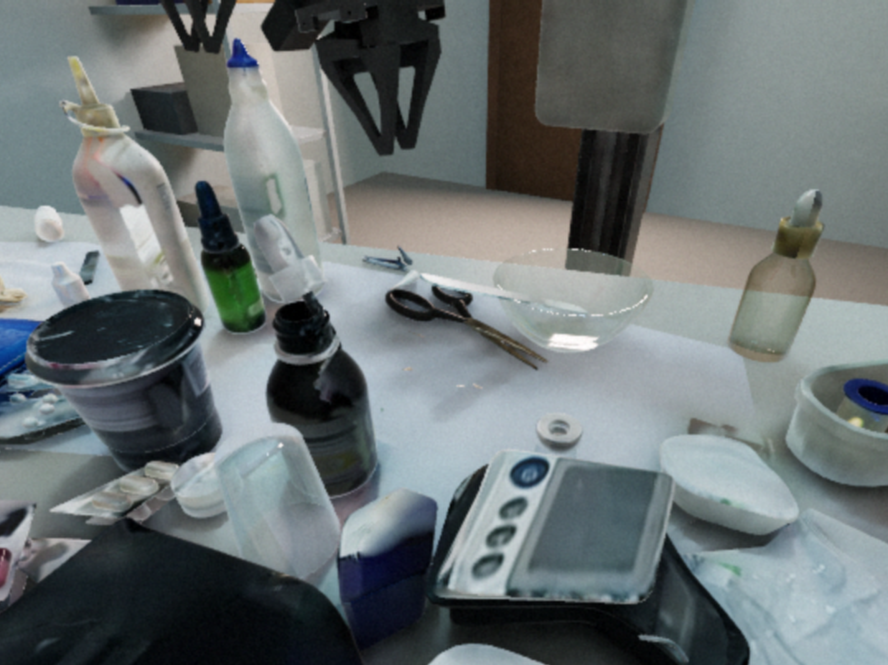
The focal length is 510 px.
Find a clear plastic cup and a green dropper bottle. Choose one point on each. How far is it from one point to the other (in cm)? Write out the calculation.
Clear plastic cup: pixel (267, 494), depth ≈ 20.9 cm
Green dropper bottle: pixel (229, 297), depth ≈ 39.2 cm
Offset across the image ≈ 15.2 cm
Depth offset = 39.2 − 20.9 = 18.3 cm
Distance = √(offset across the image² + depth offset²) = √(15.2² + 18.3²) = 23.8 cm
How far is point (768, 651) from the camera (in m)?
0.206
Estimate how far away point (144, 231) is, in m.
0.375
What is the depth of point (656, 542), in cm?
19.3
